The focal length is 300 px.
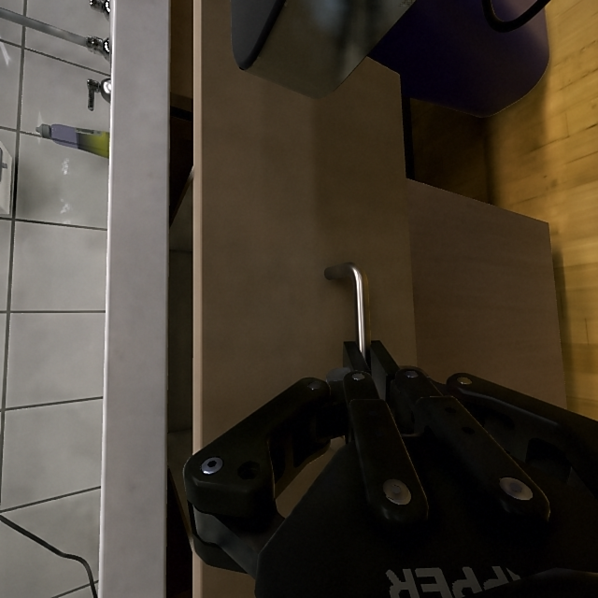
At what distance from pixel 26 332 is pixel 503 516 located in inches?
34.06

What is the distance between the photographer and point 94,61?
0.763 m

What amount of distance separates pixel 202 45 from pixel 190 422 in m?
0.594

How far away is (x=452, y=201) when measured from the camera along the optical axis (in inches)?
18.17

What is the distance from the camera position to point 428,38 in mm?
549

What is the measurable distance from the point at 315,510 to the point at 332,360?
0.383 feet

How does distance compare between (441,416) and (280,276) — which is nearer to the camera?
(441,416)

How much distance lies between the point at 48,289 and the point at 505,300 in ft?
3.051

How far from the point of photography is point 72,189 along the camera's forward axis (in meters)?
0.717

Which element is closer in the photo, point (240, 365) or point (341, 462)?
point (341, 462)

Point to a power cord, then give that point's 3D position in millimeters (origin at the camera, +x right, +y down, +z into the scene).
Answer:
[70,556], at (-467, 526, 618)

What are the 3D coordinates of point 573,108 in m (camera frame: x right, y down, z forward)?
(0.603, -0.418, 0.664)

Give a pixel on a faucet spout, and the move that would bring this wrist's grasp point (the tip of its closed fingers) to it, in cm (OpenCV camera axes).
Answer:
(45, 28), offset (-57.9, -61.3, 48.2)

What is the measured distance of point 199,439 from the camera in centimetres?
14.4

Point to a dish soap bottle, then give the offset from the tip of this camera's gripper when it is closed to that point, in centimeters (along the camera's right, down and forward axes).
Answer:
[99, 140], offset (-49.4, -39.8, 53.0)

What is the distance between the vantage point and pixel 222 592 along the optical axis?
141 millimetres

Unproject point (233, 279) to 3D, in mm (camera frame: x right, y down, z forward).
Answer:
(-34, -10, 156)

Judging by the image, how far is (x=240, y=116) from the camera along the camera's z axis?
0.167 meters

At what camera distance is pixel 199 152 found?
15.5cm

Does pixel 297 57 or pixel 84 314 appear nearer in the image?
pixel 297 57
